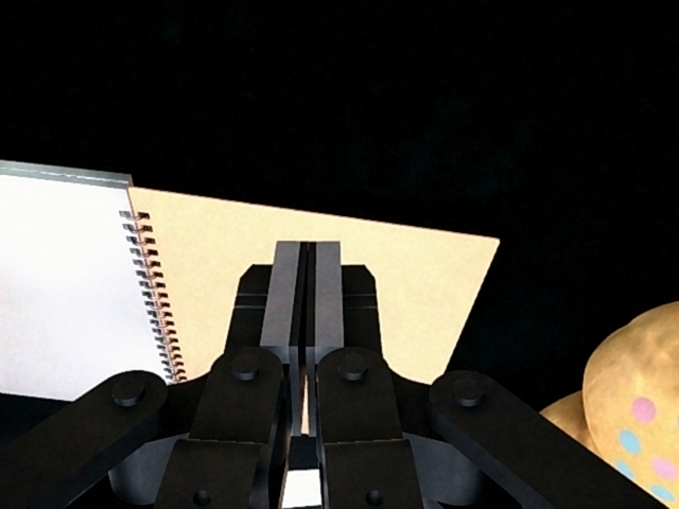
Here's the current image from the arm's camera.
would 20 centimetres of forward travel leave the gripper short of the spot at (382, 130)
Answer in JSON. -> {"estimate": false}
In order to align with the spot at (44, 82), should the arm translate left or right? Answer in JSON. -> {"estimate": "left"}
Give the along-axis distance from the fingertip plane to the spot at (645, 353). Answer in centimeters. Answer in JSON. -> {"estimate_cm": 10.1}
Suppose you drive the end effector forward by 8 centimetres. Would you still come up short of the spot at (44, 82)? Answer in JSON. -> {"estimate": true}
